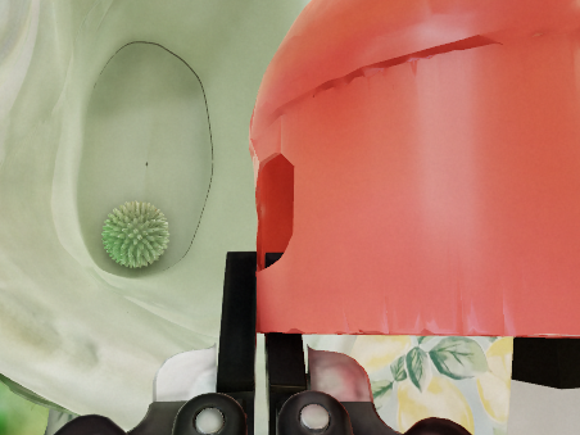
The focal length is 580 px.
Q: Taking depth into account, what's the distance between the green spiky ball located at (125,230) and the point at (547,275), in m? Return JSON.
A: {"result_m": 0.317}
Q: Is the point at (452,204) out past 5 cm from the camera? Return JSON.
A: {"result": true}
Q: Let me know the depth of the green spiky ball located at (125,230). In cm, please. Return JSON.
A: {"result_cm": 36.3}
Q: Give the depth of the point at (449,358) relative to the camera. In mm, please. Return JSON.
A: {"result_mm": 515}
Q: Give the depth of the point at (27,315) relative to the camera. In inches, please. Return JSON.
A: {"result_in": 6.9}
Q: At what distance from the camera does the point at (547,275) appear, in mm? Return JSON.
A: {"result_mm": 77}
